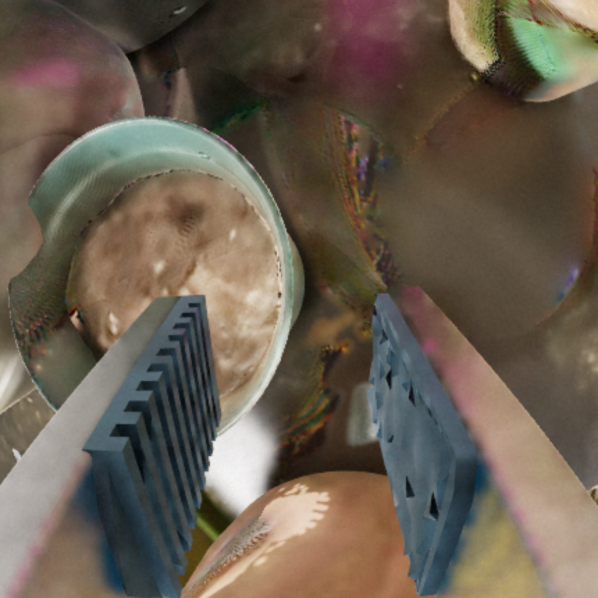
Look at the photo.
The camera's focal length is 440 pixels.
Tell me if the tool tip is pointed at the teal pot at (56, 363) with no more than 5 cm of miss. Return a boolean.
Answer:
False
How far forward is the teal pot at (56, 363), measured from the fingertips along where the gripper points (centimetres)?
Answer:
4.7 cm
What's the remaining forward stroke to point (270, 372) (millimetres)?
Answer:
25 mm
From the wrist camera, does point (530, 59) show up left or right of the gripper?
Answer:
Right
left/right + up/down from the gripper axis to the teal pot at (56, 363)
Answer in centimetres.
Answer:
7.7 cm left, 2.8 cm down
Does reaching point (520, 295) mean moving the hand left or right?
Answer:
Right
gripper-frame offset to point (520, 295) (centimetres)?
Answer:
10.2 cm right, 2.2 cm down, 10.0 cm forward
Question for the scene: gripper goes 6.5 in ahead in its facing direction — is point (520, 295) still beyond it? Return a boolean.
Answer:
False
